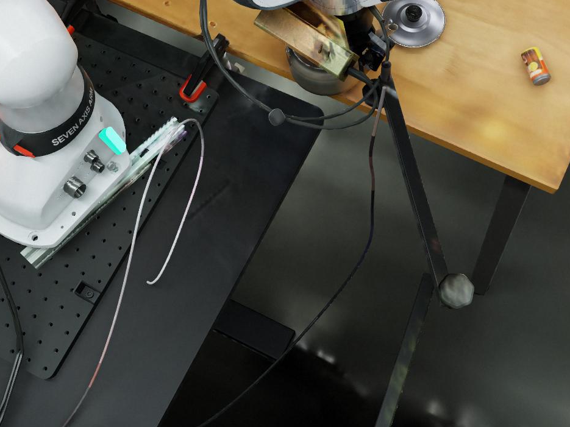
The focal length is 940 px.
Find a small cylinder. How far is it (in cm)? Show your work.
Location: (537, 63)
Edge pixels: (527, 48), (543, 83)
Size in the image = √((543 - 527)² + (83 - 48)²) = 38 px
Real size ≈ 5.5 cm
Depth = focal length · real size / size in the image = 940 · 5.5 / 38 = 136.1 cm
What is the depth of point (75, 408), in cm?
115.7
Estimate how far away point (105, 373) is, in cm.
118.7
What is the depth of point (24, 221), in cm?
118.8
